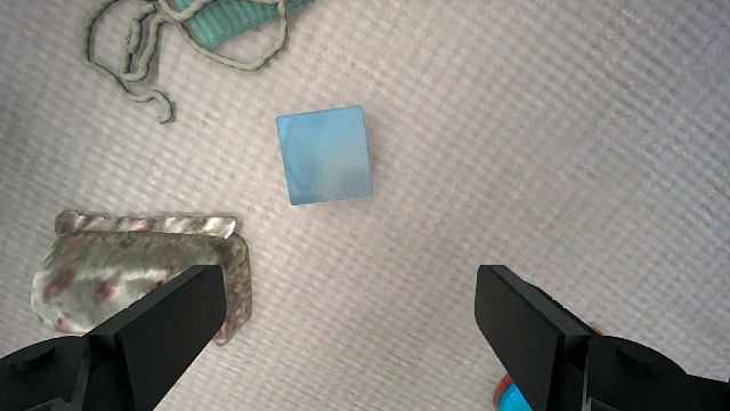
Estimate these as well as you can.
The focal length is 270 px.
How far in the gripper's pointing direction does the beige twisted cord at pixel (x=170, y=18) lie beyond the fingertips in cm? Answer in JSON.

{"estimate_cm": 11.2}

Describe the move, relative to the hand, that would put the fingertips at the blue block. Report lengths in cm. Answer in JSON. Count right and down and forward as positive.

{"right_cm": -1.4, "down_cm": -3.4, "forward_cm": 6.6}

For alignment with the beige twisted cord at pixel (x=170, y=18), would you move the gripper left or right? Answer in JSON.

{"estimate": "left"}

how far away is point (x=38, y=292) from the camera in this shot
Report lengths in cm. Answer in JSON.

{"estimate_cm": 18.7}

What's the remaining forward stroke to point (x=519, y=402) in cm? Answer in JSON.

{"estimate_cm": 9.7}

